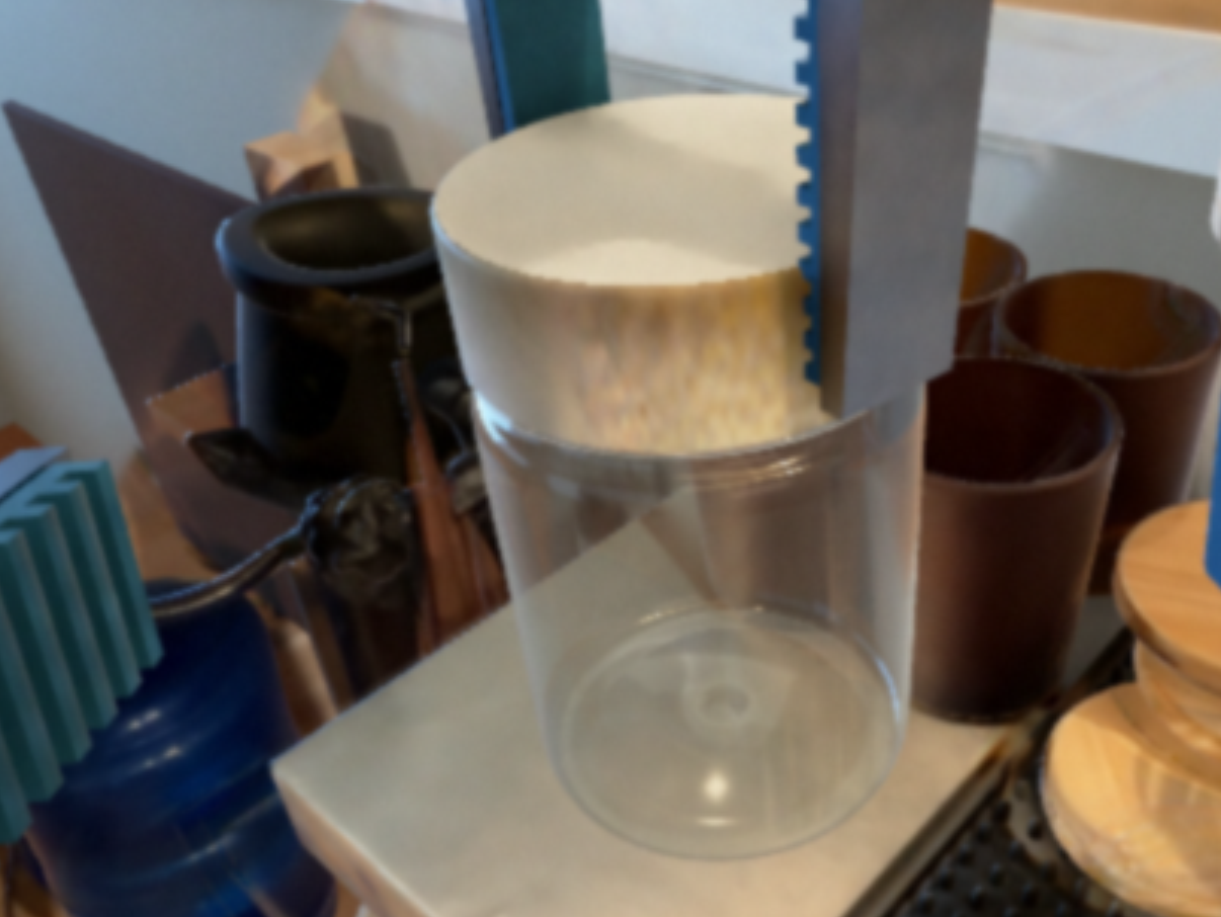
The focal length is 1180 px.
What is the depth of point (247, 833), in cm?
110.2
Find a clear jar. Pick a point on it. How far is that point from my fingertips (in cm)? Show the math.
Where the fingertips would meet: pixel (675, 515), depth ≈ 8.9 cm
Clear jar: pixel (779, 642), depth ≈ 15.2 cm
Ahead = object depth − fingertip depth = 15.2 − 8.9 = 6.3 cm
Right of the fingertips ≈ 1.0 cm
Down from the fingertips ≈ 1.7 cm
Total distance = √(ahead² + right² + down²) = √(6.3² + 1.0² + 1.7²) = 6.6 cm
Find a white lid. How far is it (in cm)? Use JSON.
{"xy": [596, 277], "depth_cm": 12.3}
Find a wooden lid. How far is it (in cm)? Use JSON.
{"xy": [1091, 784], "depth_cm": 29.6}
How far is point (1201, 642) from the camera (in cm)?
28.4
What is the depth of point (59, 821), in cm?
101.2
